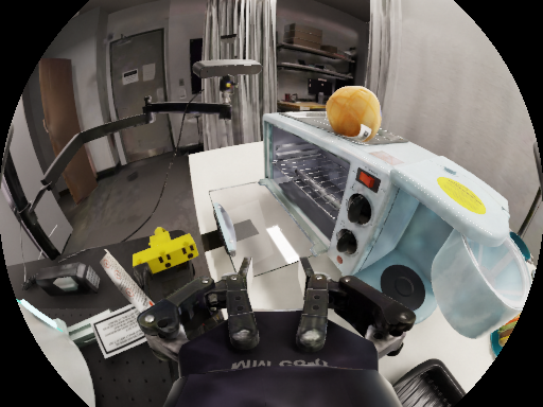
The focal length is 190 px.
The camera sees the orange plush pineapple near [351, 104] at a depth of 19.7 cm.
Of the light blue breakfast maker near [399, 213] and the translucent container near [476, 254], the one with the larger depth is the light blue breakfast maker.
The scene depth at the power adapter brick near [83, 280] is 17.2 cm.
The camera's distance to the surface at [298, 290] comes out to 26.8 cm.
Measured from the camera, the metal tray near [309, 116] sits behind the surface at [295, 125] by 10.6 cm.
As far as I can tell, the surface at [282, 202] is 38.2 cm from the camera.
